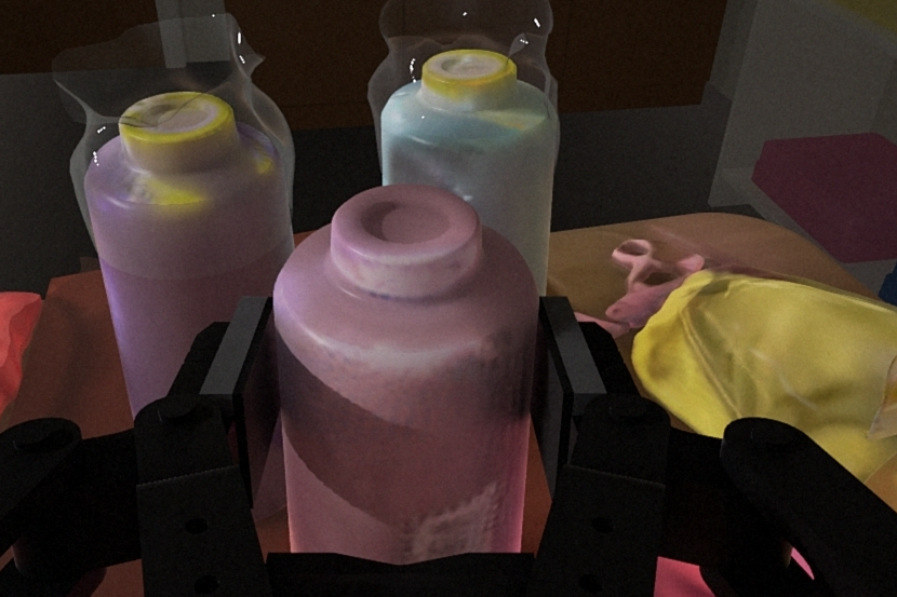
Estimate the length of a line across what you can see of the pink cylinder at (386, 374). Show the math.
Actual span ≈ 4.5 cm
Endpoints: (279, 374), (532, 374)
Apparent span = 532 - 279 = 253 px
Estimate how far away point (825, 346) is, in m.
0.24
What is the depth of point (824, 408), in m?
0.23
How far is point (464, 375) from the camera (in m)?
0.13
